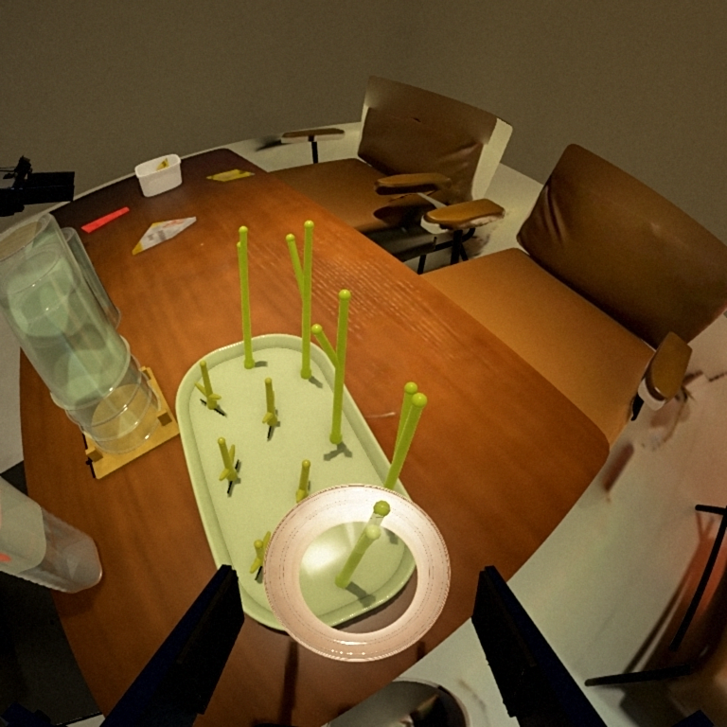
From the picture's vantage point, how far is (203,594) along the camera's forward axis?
96 mm

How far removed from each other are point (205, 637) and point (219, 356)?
0.34 metres

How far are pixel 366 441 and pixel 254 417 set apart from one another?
110 millimetres

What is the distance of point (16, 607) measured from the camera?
13.74 inches

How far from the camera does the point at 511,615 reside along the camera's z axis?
0.09 meters

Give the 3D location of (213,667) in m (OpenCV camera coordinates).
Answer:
(-0.045, 0.092, 0.080)

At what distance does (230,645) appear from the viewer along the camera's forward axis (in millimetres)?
96

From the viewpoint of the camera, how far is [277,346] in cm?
41.0

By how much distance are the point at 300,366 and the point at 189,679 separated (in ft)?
1.10

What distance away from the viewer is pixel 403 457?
0.20 m

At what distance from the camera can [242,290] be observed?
0.31 m

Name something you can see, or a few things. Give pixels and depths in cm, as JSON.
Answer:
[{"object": "white plastic bin", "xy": [148, 184], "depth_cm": 69.6}, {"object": "clear plastic bottle", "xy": [49, 559], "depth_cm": 17.9}, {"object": "drying rack", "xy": [281, 443], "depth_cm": 33.0}, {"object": "yellow cup holder", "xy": [169, 428], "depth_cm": 35.1}, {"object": "clear plastic cup", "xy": [384, 565], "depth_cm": 12.5}]

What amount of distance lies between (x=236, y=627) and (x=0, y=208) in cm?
62.4

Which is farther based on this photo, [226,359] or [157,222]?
[157,222]

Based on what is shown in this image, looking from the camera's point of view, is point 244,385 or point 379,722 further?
point 379,722

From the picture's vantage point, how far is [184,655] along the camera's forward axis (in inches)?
2.67

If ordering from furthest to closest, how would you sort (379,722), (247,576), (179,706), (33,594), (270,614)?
(379,722), (33,594), (247,576), (270,614), (179,706)

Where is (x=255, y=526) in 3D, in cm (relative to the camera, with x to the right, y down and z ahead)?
(-8.9, 13.4, 27.9)
